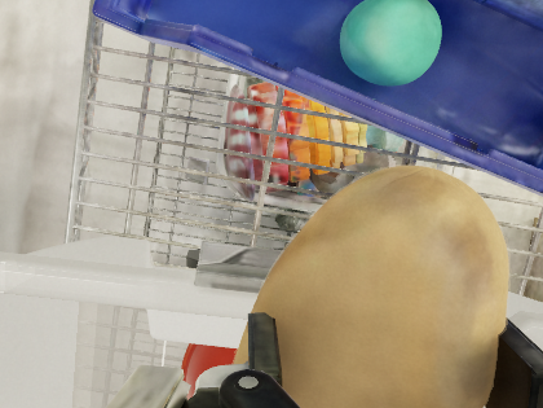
### How far away along the pointing direction is the green ball from the gripper fingertips?
25.3 centimetres

### In the camera on the hand, the green ball is how much up or down from the gripper center line?
up by 9.3 centimetres

### For the green ball, what's the left/right correction for the gripper?
right by 6.4 centimetres

